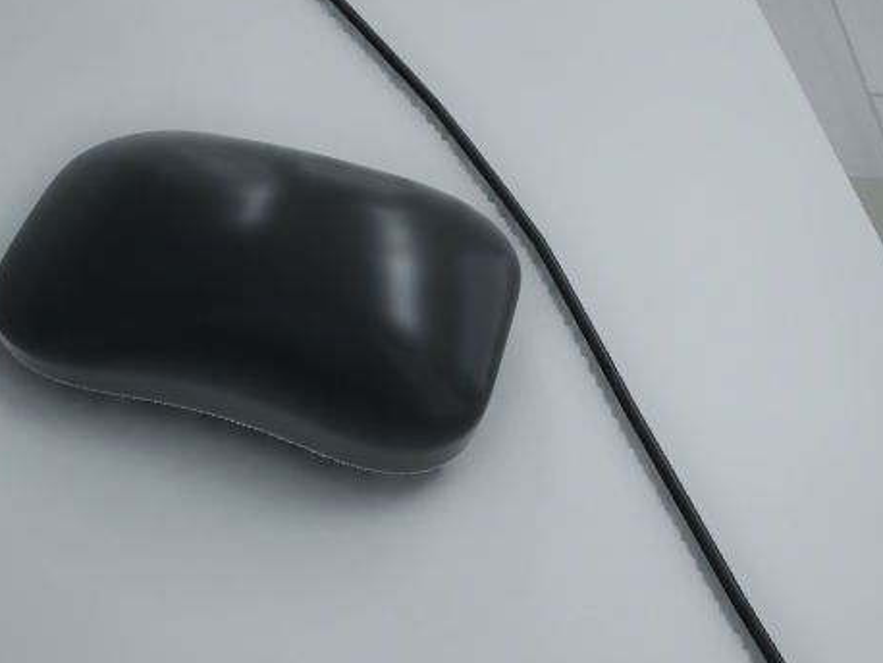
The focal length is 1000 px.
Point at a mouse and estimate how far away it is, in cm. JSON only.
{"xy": [319, 353], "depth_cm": 18.2}
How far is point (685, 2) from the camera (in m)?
0.299
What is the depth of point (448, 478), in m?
0.208
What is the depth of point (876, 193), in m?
1.294
